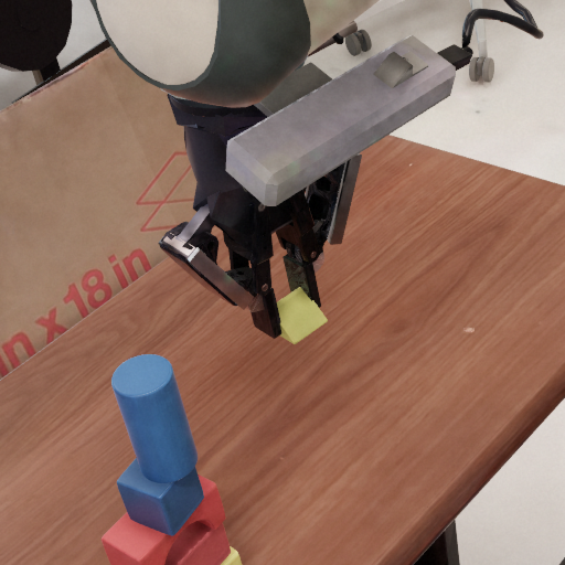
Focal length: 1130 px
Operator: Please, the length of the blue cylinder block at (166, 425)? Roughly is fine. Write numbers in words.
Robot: seven centimetres
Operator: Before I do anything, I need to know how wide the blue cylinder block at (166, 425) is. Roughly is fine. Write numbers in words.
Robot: three centimetres
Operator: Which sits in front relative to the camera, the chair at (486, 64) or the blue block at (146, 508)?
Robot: the blue block
